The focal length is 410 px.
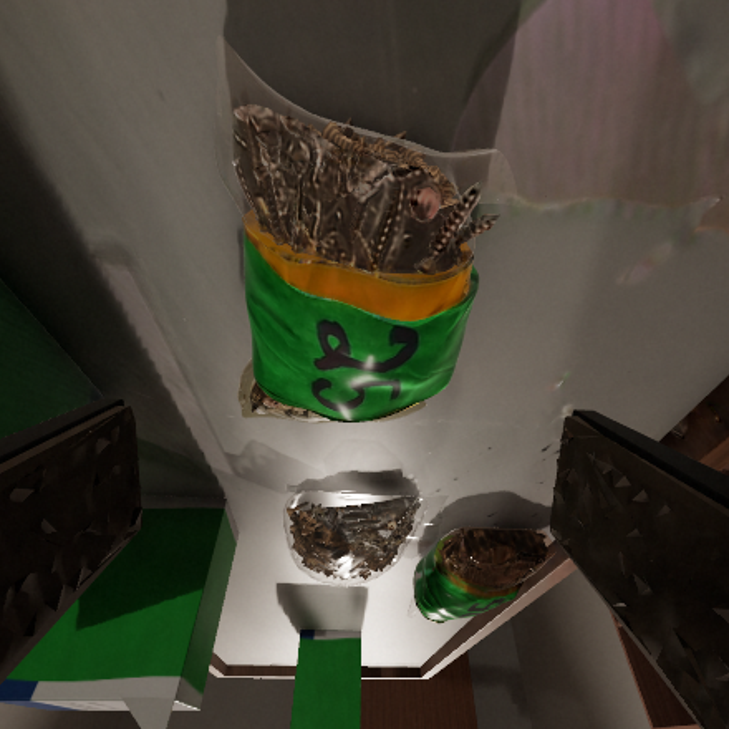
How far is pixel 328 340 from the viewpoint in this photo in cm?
11.4

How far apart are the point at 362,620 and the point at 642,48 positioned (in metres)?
0.627

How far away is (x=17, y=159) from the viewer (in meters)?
0.129

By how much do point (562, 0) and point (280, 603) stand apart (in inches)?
22.32

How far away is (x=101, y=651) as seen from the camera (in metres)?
0.223

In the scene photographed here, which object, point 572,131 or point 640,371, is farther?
point 640,371

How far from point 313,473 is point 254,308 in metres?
0.162

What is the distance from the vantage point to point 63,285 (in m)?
0.162

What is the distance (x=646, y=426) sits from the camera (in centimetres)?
22.3

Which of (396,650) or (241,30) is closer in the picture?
(241,30)

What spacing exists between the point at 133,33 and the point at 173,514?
0.263 meters

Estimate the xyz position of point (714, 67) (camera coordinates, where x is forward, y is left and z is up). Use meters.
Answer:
(0.107, -0.093, 0.079)

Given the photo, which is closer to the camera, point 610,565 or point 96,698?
point 610,565

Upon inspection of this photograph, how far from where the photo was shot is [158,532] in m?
0.269

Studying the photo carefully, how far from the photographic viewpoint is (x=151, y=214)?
14.0cm

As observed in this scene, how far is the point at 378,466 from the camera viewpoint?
25.7 centimetres

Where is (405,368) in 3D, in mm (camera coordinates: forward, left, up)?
(123, -12, -2)

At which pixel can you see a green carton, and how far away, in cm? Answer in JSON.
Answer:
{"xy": [337, 703], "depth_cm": 53.4}
